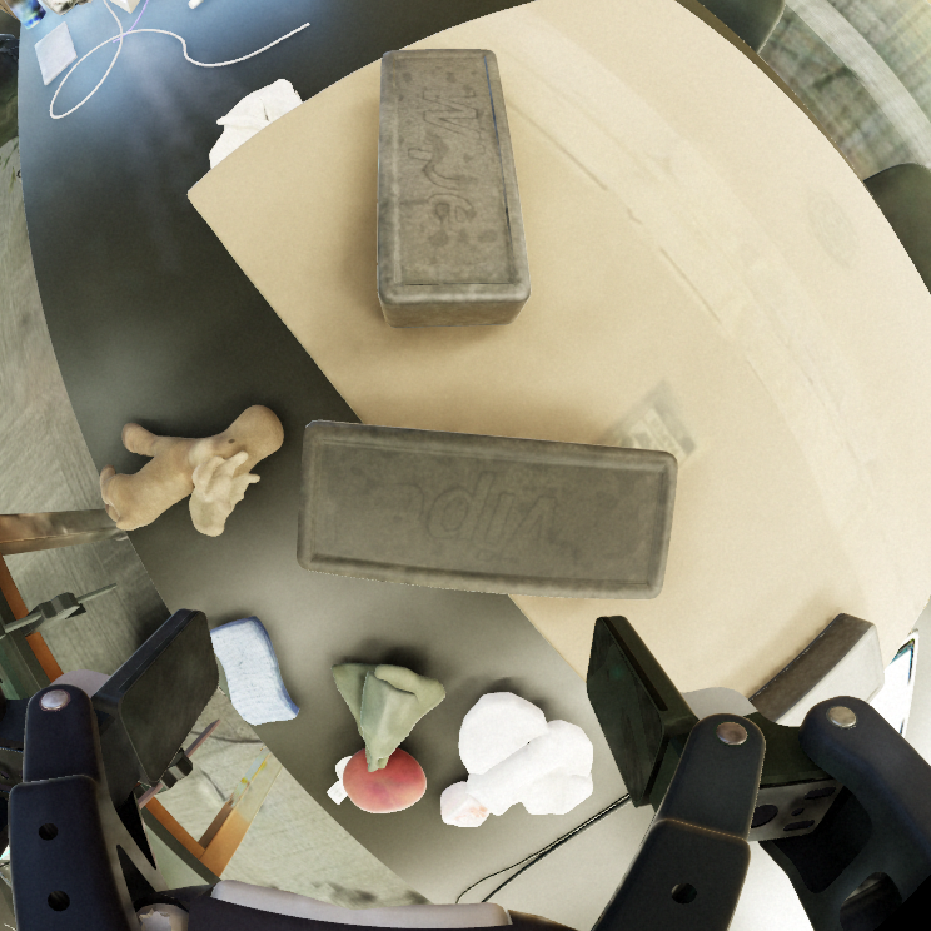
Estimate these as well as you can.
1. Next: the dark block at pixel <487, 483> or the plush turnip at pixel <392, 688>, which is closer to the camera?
The dark block, I think.
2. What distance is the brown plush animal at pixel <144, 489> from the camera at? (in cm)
The depth is 35.7 cm.
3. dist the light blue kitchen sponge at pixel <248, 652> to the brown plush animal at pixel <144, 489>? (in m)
Around 0.191 m.
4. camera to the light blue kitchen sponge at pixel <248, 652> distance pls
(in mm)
400 mm, roughly.
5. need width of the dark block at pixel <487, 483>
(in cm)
5.0 cm or so.
